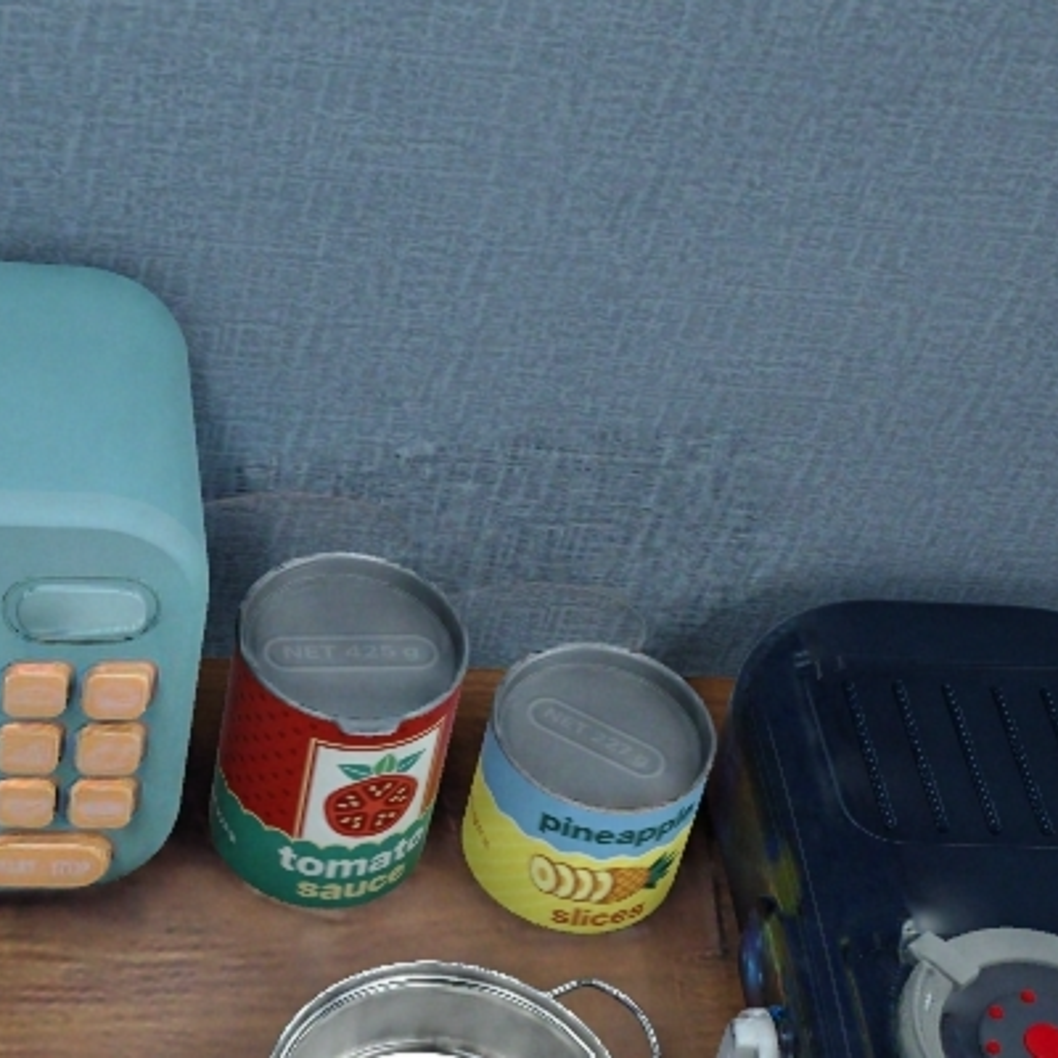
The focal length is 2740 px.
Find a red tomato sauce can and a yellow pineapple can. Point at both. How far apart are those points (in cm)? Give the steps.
Red tomato sauce can: pixel (347, 829), depth: about 77.7 cm
Yellow pineapple can: pixel (535, 858), depth: about 79.2 cm
Gap across the image: about 5.5 cm
Depth gap = 79.2 - 77.7 = 1.5 cm
Total distance = sqrt(gap across the image^2 + depth gap^2) = sqrt(5.5^2 + 1.5^2) = 5.7 cm
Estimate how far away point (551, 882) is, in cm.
79.5
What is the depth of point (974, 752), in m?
0.826
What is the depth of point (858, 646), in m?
0.848
